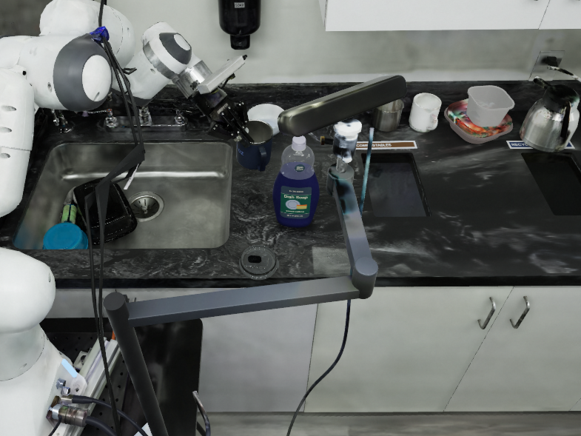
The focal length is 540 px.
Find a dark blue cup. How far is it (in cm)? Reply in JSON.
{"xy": [263, 152], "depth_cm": 130.1}
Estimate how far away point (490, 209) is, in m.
1.355
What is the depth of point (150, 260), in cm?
125.4
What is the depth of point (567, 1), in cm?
106.1
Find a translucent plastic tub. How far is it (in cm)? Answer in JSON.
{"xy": [485, 104], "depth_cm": 155.9}
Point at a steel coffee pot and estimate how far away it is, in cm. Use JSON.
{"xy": [542, 131], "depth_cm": 146.4}
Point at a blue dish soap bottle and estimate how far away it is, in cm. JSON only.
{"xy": [298, 206], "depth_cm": 126.2}
